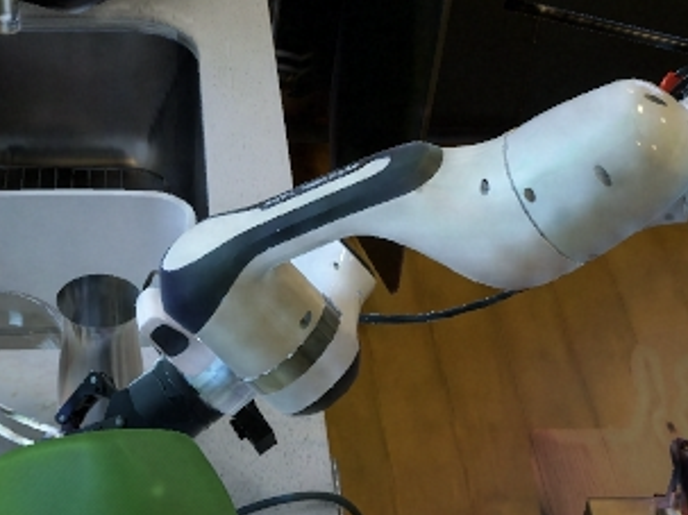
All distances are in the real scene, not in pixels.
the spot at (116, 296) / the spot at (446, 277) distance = 1.80 m
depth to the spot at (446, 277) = 3.18 m
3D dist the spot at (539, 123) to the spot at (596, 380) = 1.96 m
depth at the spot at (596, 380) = 2.97 m
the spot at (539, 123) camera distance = 1.07 m
